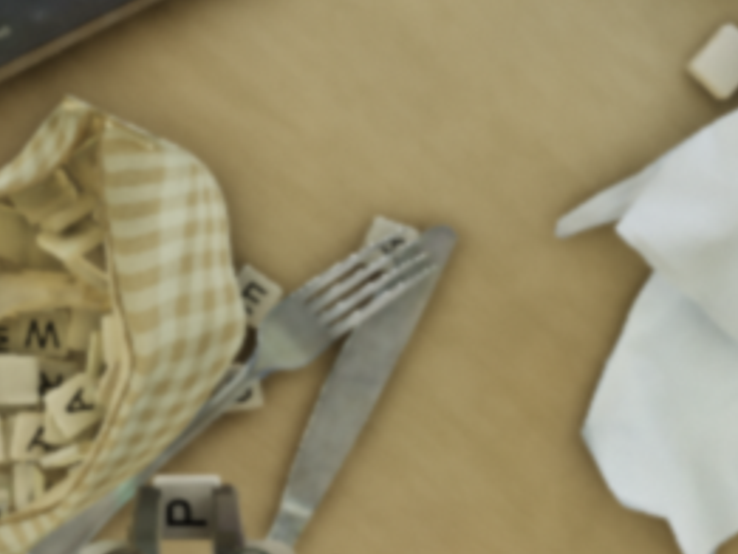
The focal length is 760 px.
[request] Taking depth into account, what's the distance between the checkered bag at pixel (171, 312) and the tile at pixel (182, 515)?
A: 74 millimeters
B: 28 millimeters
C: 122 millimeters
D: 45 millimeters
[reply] A
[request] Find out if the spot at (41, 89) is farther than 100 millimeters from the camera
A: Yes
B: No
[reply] A
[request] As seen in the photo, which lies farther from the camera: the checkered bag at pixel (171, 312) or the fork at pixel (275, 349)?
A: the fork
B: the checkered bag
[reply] A
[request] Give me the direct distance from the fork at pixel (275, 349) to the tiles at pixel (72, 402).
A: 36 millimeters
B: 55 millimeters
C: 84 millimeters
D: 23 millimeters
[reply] C
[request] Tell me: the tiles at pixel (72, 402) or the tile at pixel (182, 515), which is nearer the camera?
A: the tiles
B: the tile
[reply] B
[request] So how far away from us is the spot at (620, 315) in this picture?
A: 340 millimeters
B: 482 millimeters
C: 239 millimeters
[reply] A
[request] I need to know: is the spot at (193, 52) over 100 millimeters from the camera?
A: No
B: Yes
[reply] B
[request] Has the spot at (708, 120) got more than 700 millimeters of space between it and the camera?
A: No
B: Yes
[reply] A
